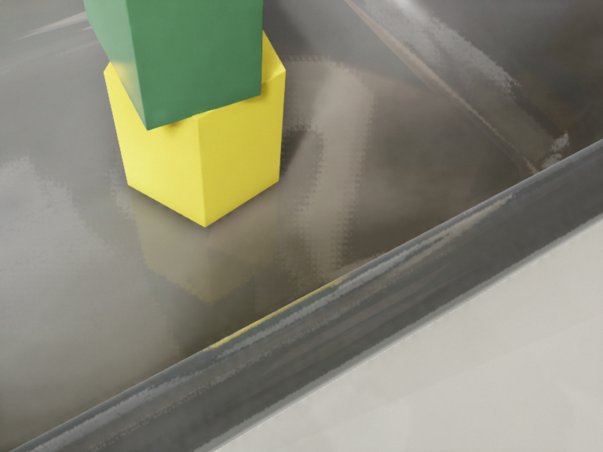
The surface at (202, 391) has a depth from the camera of 8 centimeters.
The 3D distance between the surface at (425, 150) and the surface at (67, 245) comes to 10 centimeters.
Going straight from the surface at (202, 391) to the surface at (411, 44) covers 17 centimeters.
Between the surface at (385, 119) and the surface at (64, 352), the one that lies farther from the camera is the surface at (385, 119).
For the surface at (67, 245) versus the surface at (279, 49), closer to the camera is the surface at (67, 245).
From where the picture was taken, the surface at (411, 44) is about 22 centimeters away.
